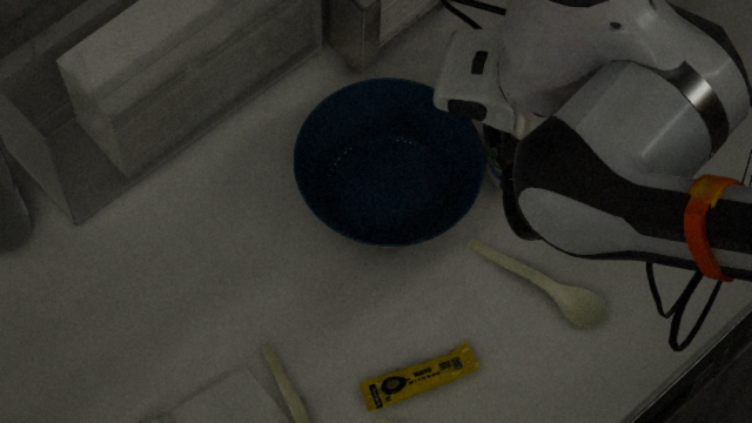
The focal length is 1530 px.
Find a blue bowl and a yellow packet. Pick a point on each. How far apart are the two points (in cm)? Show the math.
Blue bowl: pixel (432, 175), depth ≈ 147.2 cm
Yellow packet: pixel (428, 378), depth ≈ 137.6 cm
Gap across the image ≈ 18.5 cm
Depth gap = 147.2 - 137.6 = 9.6 cm
Straight-line distance = √(gap across the image² + depth gap²) = √(18.5² + 9.6²) = 20.8 cm
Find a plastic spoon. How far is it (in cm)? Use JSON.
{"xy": [575, 297], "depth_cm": 142.2}
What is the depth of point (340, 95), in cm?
144.2
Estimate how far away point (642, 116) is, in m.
0.986
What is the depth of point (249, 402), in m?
1.370
